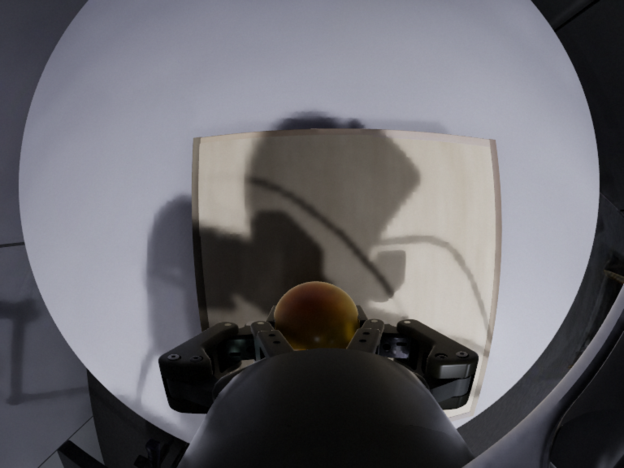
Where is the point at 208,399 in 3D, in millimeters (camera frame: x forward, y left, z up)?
(88, 41, -66)

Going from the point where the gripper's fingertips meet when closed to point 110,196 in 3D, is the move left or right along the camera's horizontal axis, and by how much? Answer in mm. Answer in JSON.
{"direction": "left", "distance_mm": 249}

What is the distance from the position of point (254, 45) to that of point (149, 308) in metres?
0.33

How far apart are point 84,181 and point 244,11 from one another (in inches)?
11.84

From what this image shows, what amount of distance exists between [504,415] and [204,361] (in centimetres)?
188.4

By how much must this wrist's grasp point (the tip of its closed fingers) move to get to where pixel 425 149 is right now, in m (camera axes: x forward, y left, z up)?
(0.012, -0.093, 0.136)

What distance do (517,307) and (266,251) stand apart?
317 millimetres

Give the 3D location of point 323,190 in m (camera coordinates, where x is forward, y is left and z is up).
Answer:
(0.211, -0.009, 0.034)

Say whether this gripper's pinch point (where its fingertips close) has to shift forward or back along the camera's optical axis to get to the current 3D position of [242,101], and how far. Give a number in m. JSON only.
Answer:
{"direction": "forward", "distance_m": 0.062}

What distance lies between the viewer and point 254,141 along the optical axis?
0.21m

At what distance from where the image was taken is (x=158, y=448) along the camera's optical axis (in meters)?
0.29

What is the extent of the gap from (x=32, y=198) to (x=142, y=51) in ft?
0.94

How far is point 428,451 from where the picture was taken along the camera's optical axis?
0.096ft

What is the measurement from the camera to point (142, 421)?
1.06 m

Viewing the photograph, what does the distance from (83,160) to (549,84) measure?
0.69 meters

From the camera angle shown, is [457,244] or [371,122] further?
[371,122]

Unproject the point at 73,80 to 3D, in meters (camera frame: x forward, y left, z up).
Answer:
(0.253, 0.371, 0.240)

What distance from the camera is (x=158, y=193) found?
0.26 metres

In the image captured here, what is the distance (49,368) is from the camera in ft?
2.39

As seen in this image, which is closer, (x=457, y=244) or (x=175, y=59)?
(x=457, y=244)

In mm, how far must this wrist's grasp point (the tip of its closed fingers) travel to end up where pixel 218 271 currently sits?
89

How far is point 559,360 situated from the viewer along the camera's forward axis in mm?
1071

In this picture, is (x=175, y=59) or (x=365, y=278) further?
(x=175, y=59)

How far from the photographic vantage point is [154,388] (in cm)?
27.5

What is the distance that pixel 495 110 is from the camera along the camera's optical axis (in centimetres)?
25.8
